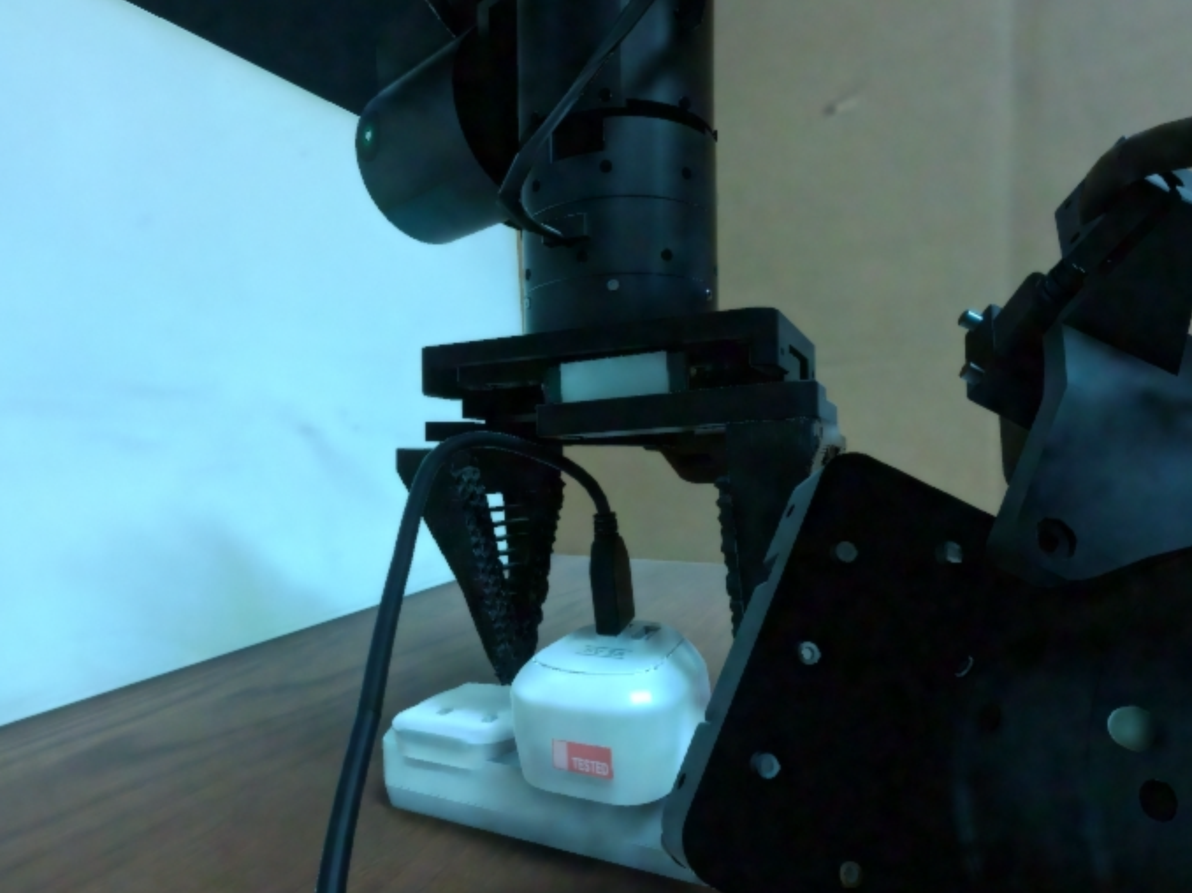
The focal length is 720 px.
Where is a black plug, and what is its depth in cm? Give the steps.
Position in the image: (607, 559)
Edge pixels: (604, 515), (616, 637)
Size in the image = √((616 − 604)² + (637 − 515)²) = 123 px
Physical size ≈ 3.7 cm
Distance = focal length × physical size ÷ size in the image = 720 × 3.7 ÷ 123 = 21.7 cm
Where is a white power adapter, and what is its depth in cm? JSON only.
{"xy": [633, 747], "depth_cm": 18.2}
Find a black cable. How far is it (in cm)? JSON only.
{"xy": [336, 837], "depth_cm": 10.2}
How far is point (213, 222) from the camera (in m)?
0.419
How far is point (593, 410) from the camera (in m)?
0.180
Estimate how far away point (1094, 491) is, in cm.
10.4
